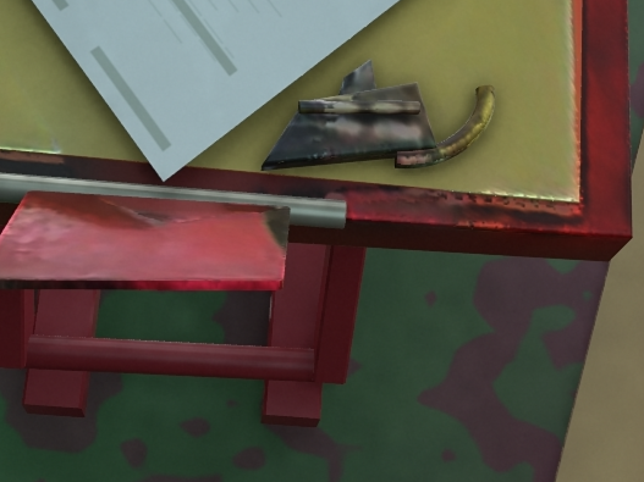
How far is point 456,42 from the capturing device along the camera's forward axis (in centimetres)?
78.9

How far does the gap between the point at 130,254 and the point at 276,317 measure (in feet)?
2.316

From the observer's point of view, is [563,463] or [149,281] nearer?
[149,281]

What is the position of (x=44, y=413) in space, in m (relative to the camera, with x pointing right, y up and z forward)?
(-0.290, -0.180, 1.330)

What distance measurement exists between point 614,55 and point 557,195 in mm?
108

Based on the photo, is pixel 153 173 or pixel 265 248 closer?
pixel 265 248

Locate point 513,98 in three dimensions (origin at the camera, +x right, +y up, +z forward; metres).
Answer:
(0.120, 0.089, 0.780)

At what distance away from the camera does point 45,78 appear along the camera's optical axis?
29.64 inches

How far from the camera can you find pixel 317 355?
1.293 metres

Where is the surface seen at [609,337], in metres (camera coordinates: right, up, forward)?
(0.327, -0.110, 1.420)

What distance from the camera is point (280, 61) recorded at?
29.52 inches

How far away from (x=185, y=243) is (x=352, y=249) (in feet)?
1.880

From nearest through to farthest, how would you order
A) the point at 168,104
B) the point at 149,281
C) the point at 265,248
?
the point at 149,281
the point at 265,248
the point at 168,104

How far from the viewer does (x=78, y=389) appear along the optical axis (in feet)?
4.268

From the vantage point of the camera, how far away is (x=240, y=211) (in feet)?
2.363

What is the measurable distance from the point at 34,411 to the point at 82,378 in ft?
0.223

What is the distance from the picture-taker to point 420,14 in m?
0.793

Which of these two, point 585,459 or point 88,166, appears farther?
point 585,459

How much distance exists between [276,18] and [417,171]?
12.5 cm

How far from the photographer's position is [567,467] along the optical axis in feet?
4.482

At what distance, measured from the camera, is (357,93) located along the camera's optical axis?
0.754 metres

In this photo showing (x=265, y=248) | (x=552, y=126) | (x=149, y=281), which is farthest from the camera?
(x=552, y=126)

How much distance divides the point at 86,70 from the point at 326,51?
0.467 ft
